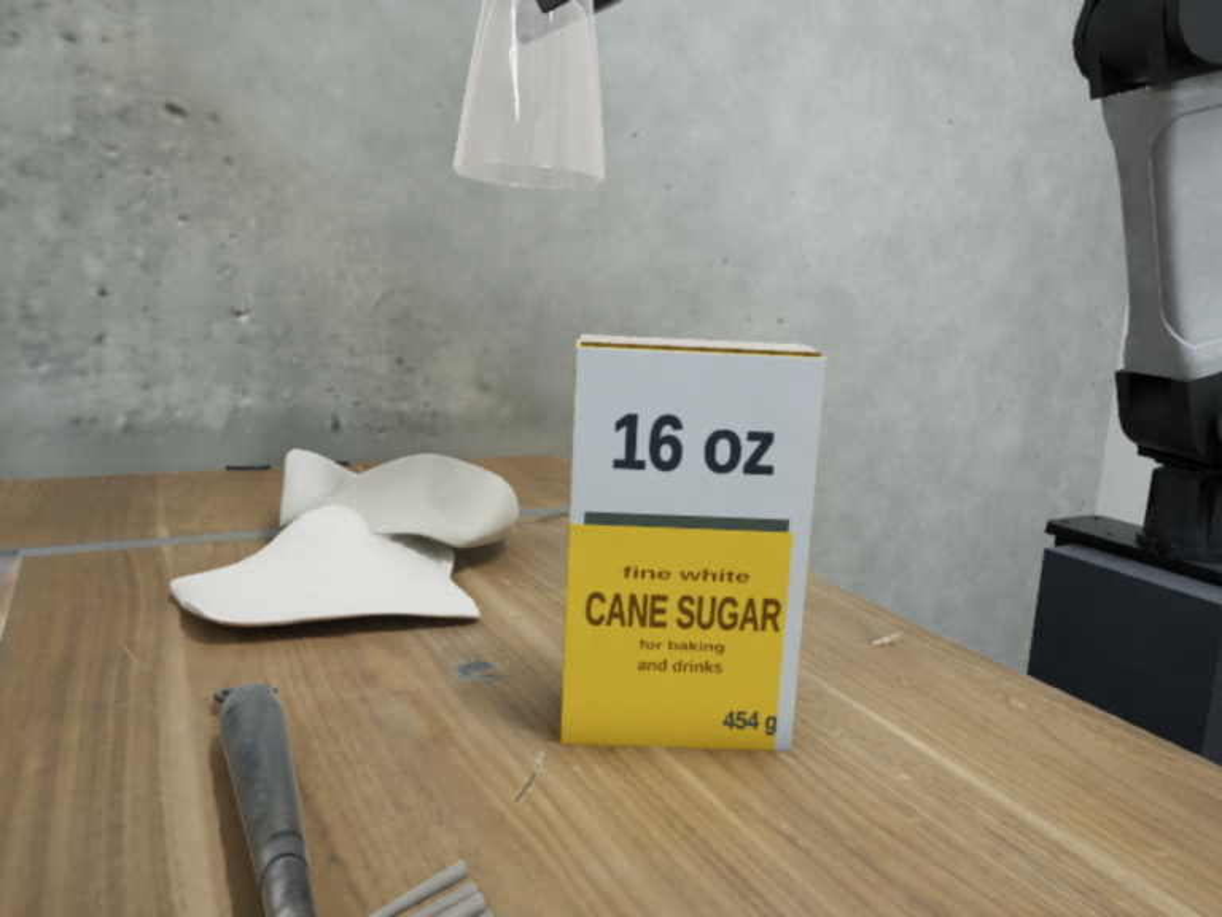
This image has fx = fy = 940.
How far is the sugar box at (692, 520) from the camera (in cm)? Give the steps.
Actual size: about 16.8 cm
Edge pixels: (682, 747), (701, 340)
Apparent size = sqrt((701 - 682)^2 + (747 - 340)^2) = 407 px
Depth = focal length * actual size / apparent size = 940 * 16.8 / 407 = 38.8 cm
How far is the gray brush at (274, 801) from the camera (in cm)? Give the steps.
Actual size: about 1.9 cm
Edge pixels: (238, 808), (299, 797)
Apparent size = sqrt((299 - 238)^2 + (808 - 797)^2) = 62 px
Depth = focal length * actual size / apparent size = 940 * 1.9 / 62 = 28.8 cm
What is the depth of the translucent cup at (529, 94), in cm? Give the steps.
Actual size: about 7.1 cm
Edge pixels: (466, 94), (599, 94)
Apparent size = 599 - 466 = 133 px
Depth = focal length * actual size / apparent size = 940 * 7.1 / 133 = 50.2 cm
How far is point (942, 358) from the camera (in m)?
1.234
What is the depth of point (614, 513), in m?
0.372
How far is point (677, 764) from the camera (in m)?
0.378
